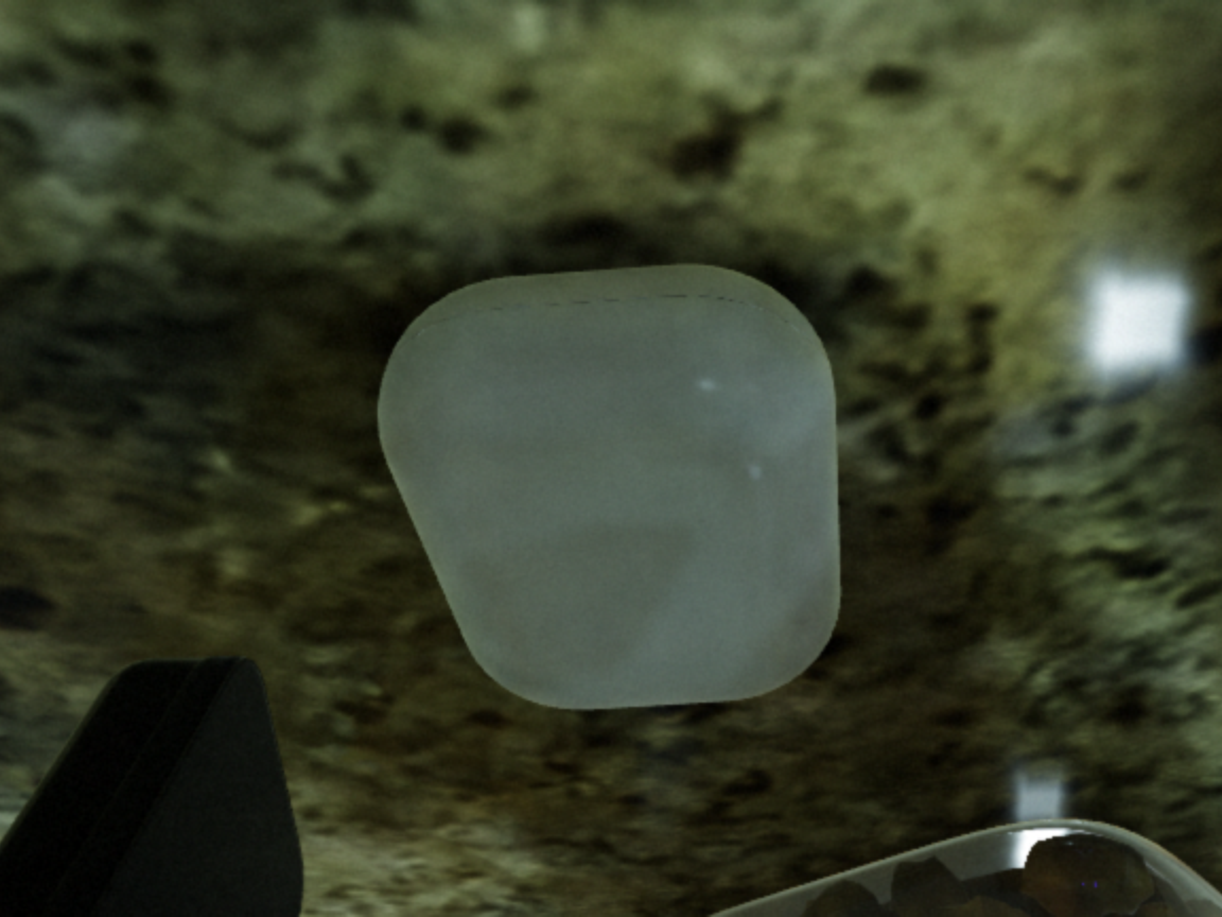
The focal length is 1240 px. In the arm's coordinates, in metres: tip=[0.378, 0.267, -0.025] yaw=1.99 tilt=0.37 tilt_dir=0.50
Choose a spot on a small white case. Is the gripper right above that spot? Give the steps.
Small white case: pixel (522, 408)
Where the gripper would land: (763, 217)
Error right in the image ≈ -0.022 m
Error up in the image ≈ -0.005 m
Image right, in the arm's axes = (cos(yaw), sin(yaw)) = (cos(1.99), sin(1.99)) = (-0.407, 0.913)
Image up, in the arm's axes = (-sin(yaw), cos(yaw)) = (-0.913, -0.407)
Move = error right * image right + error up * image up = -0.022 * (-0.407, 0.913) + (-0.005) * (-0.913, -0.407) = (0.014, -0.018) m
Goal = tip + move = (0.378, 0.267) + (0.014, -0.018) = (0.392, 0.249) m
Distance to move = sqrt(0.014^2 + (-0.018)^2) = 0.023 m
Lined up (within 0.02 m)? 0.023 >= 0.02, so no
